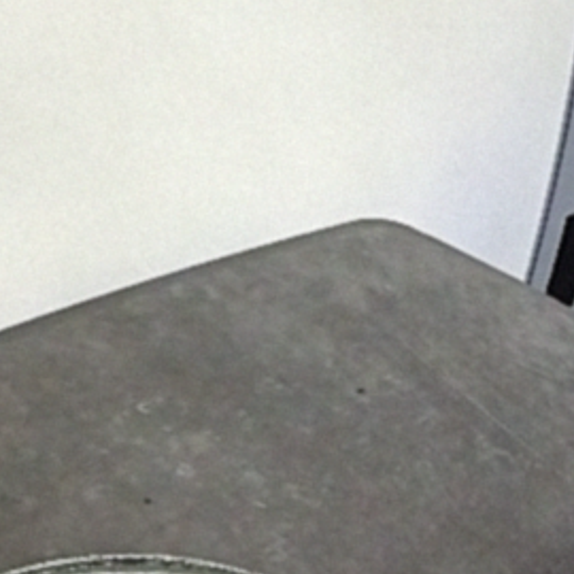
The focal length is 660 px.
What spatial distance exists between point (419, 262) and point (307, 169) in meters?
0.184

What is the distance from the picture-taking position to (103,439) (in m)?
0.478

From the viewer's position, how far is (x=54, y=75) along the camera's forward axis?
1.832ft

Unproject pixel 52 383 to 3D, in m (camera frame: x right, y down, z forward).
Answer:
(-0.202, 0.080, 0.534)

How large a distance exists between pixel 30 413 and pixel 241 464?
0.180m

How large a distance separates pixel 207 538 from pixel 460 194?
889mm

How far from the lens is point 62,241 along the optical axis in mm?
631

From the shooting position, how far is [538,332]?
27.91 inches

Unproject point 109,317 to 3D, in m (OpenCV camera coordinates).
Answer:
(-0.177, 0.029, 0.640)

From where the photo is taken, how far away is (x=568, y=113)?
136.6 cm

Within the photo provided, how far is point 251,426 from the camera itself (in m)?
0.510

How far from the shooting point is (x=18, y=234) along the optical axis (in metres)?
0.592

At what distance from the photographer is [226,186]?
29.90 inches

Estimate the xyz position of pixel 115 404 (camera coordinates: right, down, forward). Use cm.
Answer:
(-14.0, 9.5, 51.7)

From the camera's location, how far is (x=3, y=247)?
585mm
